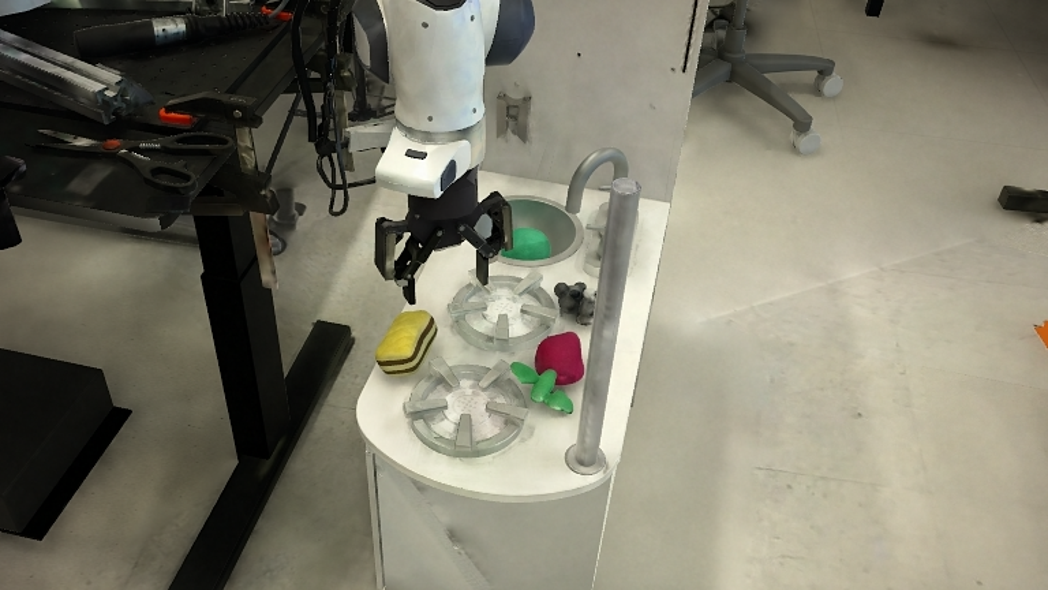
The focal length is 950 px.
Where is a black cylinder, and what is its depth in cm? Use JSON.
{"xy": [97, 38], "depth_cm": 107.8}
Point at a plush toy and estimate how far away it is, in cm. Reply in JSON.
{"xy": [556, 358], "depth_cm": 108.6}
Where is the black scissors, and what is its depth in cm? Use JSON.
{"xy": [150, 170], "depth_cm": 93.5}
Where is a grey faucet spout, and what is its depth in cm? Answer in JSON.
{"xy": [584, 174], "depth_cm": 118.5}
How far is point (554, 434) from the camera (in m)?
1.051
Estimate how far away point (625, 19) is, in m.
1.242
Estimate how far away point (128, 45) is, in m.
1.094
